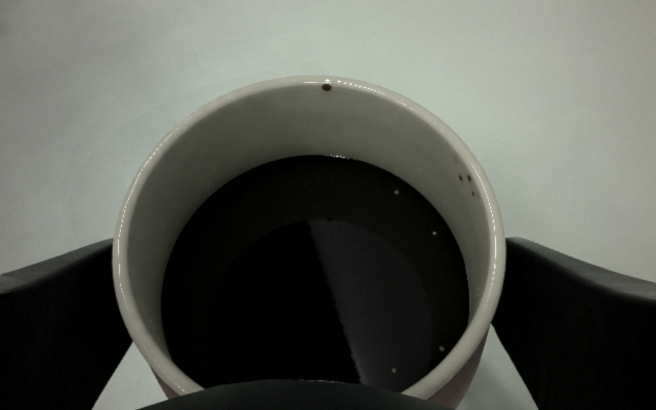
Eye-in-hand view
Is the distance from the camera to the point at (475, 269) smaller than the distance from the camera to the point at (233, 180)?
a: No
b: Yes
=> b
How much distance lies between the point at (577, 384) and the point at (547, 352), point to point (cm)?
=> 1.2 cm
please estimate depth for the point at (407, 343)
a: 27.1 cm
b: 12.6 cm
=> b
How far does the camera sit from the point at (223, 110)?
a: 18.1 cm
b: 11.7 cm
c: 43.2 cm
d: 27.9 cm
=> b
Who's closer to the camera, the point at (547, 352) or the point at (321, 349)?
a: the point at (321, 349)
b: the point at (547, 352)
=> b
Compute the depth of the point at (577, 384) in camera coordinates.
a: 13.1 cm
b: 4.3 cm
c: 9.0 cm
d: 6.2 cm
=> c
